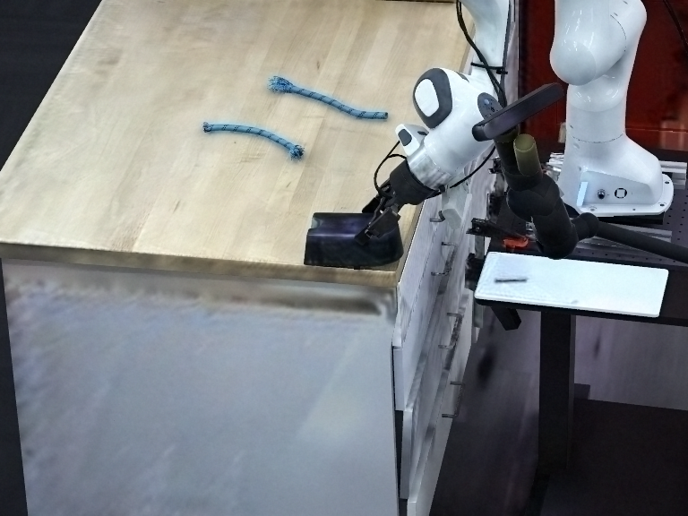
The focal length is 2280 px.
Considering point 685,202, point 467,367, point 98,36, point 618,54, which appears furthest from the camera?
point 467,367

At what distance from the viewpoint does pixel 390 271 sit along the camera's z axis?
4040mm

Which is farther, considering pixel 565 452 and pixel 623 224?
pixel 565 452

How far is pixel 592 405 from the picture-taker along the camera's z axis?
488.6 cm

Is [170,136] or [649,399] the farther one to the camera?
[649,399]

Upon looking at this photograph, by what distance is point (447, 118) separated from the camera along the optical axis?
3894 millimetres

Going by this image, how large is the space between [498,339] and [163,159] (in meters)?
1.215

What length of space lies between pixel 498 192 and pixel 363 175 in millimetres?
353

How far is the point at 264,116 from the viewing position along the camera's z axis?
4.512 m

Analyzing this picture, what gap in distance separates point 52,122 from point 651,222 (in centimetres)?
120.3

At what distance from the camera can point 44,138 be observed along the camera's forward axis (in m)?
4.478

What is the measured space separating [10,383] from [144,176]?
1078mm

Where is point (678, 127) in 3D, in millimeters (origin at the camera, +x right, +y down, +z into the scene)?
(845, -329, 5755)

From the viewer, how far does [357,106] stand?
452.8 centimetres

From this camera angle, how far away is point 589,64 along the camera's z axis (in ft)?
13.374

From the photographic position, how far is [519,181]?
3.763m

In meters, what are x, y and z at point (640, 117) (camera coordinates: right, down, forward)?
(0.751, -0.354, 5.760)
